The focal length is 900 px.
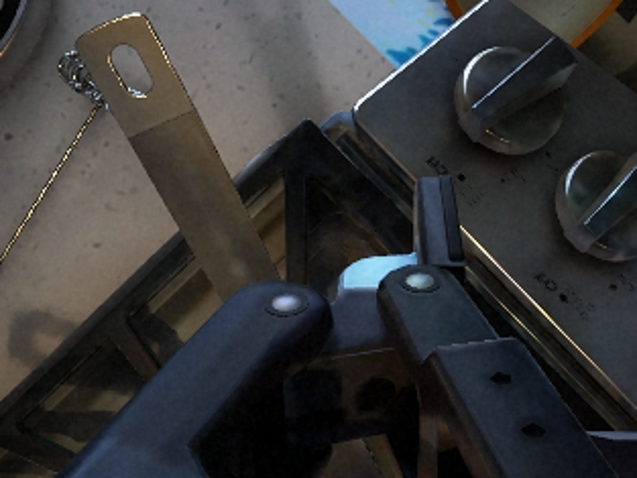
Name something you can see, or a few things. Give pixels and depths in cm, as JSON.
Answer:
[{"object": "range knob", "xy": [507, 92], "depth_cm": 39.0}, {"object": "wire whisk", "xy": [72, 149], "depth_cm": 44.5}, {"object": "metallic utensil", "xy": [176, 147], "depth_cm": 24.6}]

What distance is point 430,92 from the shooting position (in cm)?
42.4

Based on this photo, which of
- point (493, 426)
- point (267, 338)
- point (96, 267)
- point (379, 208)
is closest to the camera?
point (493, 426)

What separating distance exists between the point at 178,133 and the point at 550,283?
21.8 cm

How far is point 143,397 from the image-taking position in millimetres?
103

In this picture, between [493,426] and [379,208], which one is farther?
[379,208]

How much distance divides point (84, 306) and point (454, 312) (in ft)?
1.196

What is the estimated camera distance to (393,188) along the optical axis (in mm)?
428

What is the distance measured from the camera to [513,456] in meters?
0.085

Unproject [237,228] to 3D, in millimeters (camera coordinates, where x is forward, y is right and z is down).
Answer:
(259, -23, -3)

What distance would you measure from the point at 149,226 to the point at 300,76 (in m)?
0.107

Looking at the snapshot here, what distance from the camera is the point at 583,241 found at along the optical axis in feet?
1.284

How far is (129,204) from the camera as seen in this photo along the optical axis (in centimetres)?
45.7

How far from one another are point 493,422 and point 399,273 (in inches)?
1.56

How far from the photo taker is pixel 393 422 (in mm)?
127

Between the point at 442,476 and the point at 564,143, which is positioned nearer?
the point at 442,476

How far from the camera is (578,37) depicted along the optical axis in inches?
36.83

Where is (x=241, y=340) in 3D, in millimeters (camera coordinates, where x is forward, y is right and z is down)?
(113, -10, 13)
